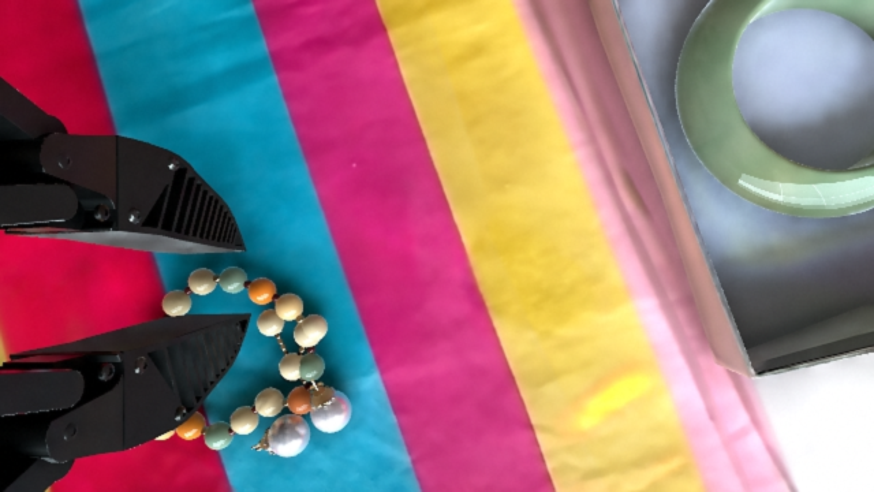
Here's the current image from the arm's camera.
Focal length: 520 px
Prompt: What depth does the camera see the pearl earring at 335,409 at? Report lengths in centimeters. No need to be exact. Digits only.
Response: 18

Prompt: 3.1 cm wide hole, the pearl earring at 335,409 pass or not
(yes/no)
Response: yes

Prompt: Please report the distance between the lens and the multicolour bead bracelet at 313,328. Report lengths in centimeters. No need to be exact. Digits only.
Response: 18

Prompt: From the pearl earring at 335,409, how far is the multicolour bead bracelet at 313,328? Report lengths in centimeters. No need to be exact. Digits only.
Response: 3

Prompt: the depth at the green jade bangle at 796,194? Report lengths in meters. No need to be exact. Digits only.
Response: 0.16

